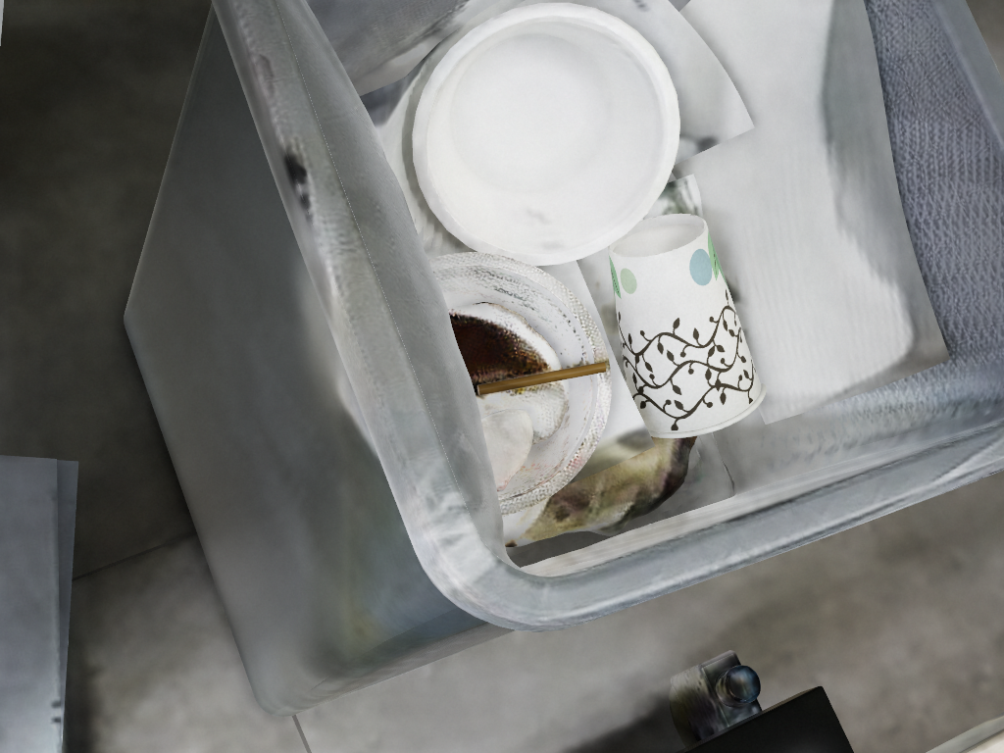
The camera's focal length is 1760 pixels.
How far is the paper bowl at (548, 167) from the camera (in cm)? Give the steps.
True size ≈ 15.4 cm
Edges: (419, 100), (674, 164)
Size in pixels = √((674 - 419)² + (164 - 100)²) = 263 px
Depth = focal length × true size / size in pixels = 1760 × 15.4 / 263 = 103.1 cm
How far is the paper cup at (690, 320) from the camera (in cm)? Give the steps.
True size ≈ 7.2 cm
Edges: (620, 347), (734, 305)
Size in pixels = √((734 - 620)² + (347 - 305)²) = 121 px
Depth = focal length × true size / size in pixels = 1760 × 7.2 / 121 = 104.7 cm
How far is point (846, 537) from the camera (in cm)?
146.3
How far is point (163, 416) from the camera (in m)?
1.27
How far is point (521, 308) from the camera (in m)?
1.02
